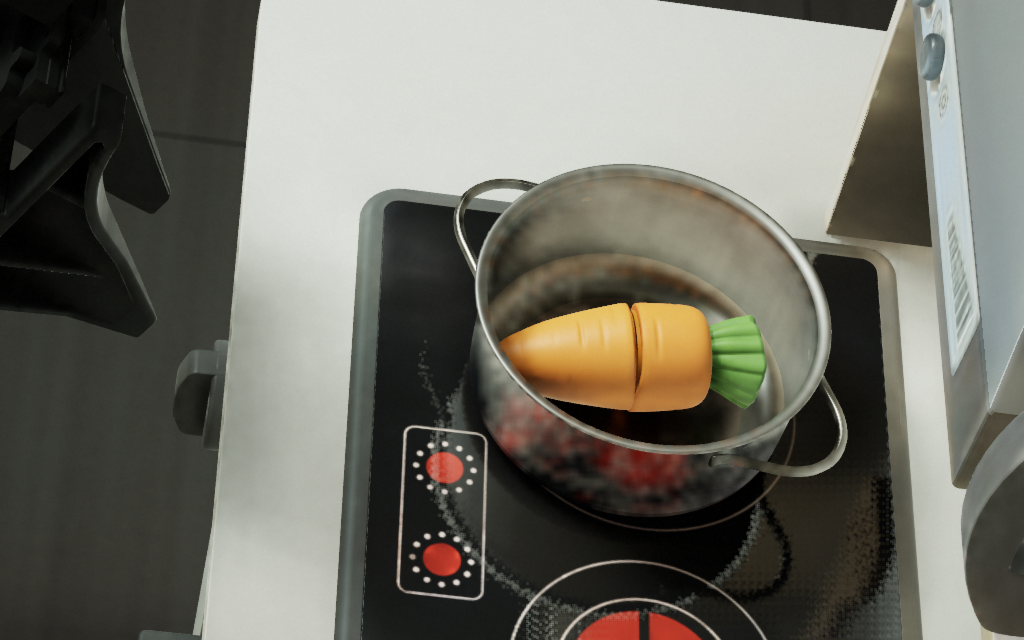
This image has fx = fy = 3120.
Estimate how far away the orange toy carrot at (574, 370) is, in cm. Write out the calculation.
Physical span ≈ 3.0 cm
Opposite edges: (563, 316), (582, 403)
Apparent span = √((582 − 563)² + (403 − 316)²) = 89 px
Depth = focal length × physical span / apparent span = 3120 × 3.0 / 89 = 105.2 cm
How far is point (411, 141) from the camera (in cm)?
113.9
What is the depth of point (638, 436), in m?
1.070
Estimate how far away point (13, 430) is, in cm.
170.2
